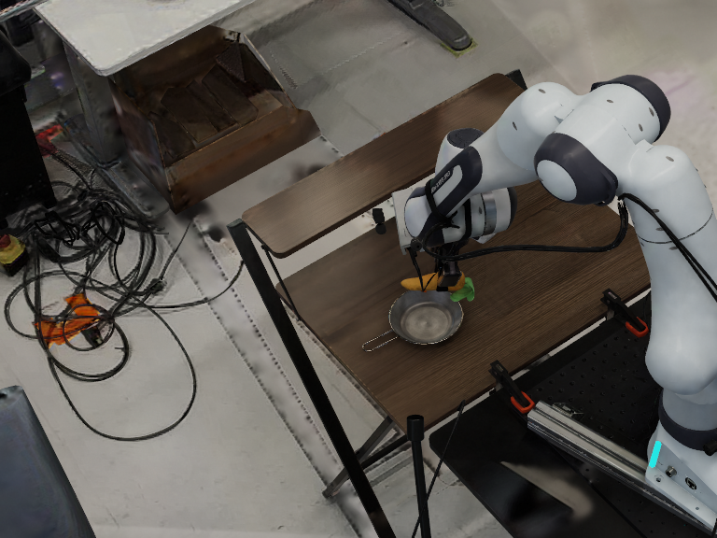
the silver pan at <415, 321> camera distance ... 2.69 m.
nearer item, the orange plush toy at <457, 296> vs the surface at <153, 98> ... The orange plush toy at <457, 296>.
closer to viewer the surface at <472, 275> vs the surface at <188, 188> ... The surface at <472, 275>.
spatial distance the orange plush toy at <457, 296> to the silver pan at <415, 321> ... 0.11 m.
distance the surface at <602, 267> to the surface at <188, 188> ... 1.50 m.
